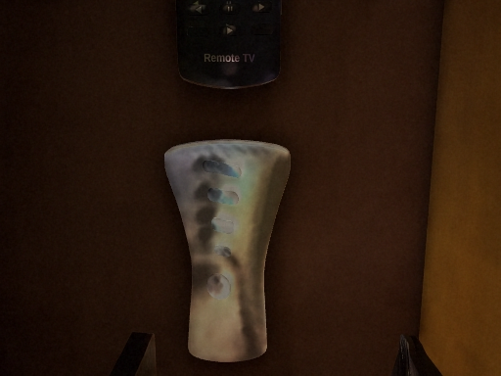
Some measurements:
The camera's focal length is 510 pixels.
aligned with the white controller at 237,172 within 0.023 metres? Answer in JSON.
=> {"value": false}
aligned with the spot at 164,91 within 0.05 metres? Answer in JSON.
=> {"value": false}
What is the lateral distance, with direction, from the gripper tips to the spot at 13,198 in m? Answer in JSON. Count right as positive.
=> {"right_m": -0.137}
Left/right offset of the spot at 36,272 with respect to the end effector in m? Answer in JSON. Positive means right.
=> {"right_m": -0.127}
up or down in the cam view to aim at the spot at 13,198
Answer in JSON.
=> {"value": "up"}
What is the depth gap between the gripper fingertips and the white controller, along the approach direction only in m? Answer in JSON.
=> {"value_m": 0.093}
